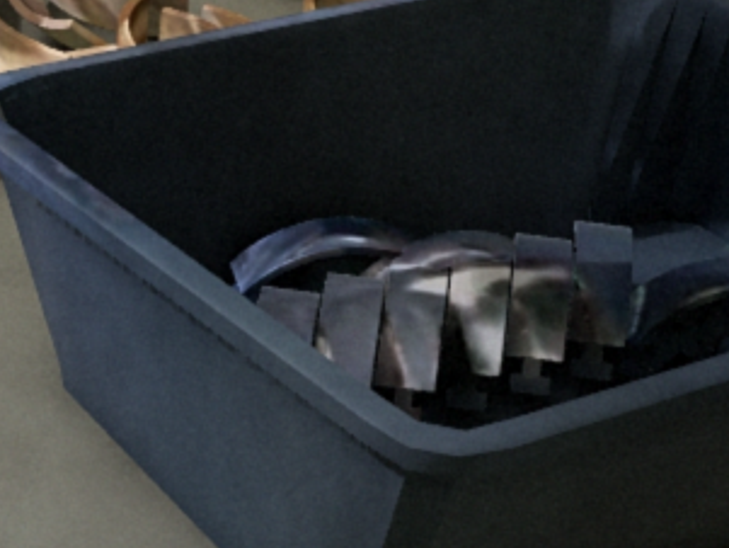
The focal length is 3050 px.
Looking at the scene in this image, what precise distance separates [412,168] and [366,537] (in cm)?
23.8

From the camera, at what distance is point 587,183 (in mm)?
1172

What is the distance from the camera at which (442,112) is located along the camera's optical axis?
44.77 inches

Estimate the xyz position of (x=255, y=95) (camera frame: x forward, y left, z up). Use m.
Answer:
(1.094, 0.039, 0.064)

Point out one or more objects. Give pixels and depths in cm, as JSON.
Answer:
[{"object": "curved shoes", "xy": [376, 299], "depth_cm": 105.2}]

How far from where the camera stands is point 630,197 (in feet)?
3.864

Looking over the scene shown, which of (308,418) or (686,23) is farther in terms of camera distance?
(686,23)

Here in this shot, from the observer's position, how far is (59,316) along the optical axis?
41.08 inches

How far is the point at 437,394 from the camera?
3.525ft

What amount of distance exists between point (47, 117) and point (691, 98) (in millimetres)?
261

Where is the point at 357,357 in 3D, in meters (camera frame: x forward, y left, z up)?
(1.033, 0.002, -0.028)

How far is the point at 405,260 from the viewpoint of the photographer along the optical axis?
1083 mm

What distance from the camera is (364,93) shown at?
111.8cm

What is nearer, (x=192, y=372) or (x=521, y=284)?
(x=192, y=372)

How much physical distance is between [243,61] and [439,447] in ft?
0.810

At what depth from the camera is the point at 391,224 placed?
113.3 cm

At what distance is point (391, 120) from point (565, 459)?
0.234m

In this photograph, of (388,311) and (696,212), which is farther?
(696,212)
